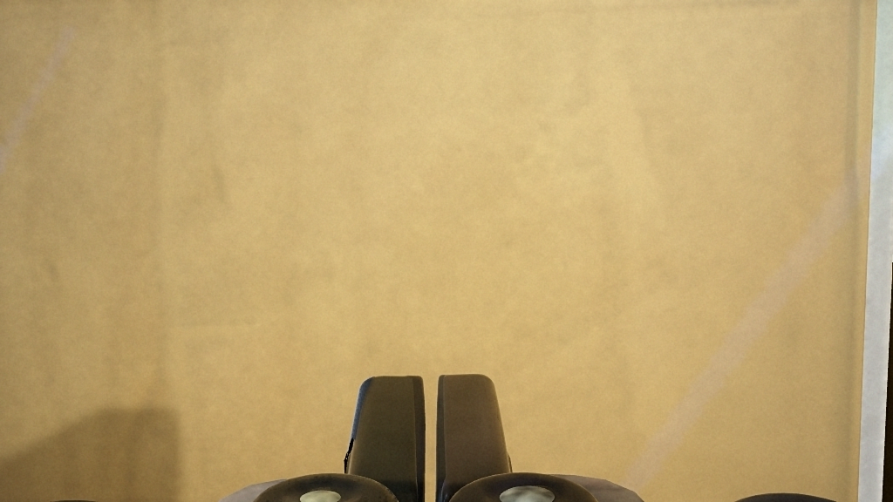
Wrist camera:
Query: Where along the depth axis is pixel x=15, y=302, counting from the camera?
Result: Around 210mm
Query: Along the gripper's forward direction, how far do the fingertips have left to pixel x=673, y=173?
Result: Around 80mm
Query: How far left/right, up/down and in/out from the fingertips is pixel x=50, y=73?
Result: 72mm left / 44mm up / 80mm forward
